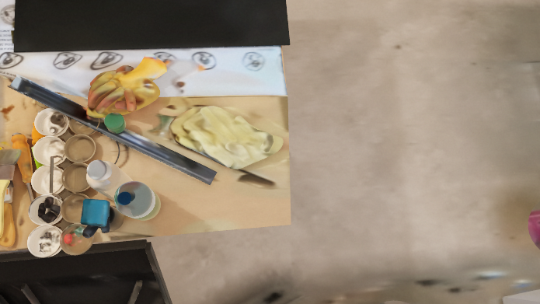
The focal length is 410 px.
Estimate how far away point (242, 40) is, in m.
1.191
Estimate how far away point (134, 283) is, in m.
1.326
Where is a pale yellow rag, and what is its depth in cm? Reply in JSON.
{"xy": [195, 128], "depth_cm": 106.7}
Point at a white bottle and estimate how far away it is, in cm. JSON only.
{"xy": [100, 171], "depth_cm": 81.7}
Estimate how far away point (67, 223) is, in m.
0.969
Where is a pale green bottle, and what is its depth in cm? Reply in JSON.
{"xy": [137, 199], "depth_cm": 82.0}
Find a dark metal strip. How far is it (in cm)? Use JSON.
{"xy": [178, 162], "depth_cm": 105.4}
